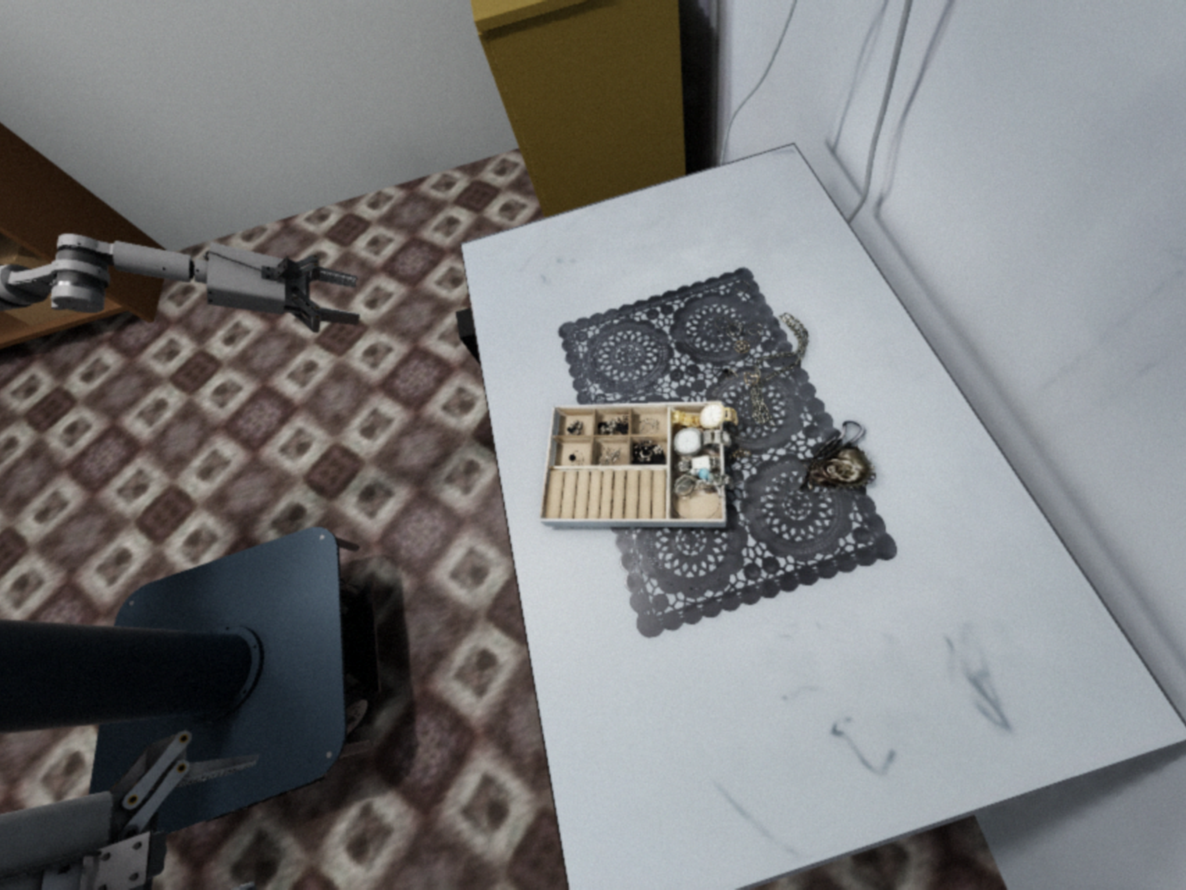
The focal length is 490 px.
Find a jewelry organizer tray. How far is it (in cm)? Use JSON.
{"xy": [590, 483], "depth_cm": 59.7}
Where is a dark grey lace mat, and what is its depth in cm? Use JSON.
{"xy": [764, 477], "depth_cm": 59.2}
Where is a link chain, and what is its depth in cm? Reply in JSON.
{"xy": [761, 422], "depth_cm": 62.0}
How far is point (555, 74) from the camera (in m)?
1.149
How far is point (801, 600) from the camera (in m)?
0.532
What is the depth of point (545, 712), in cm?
51.4
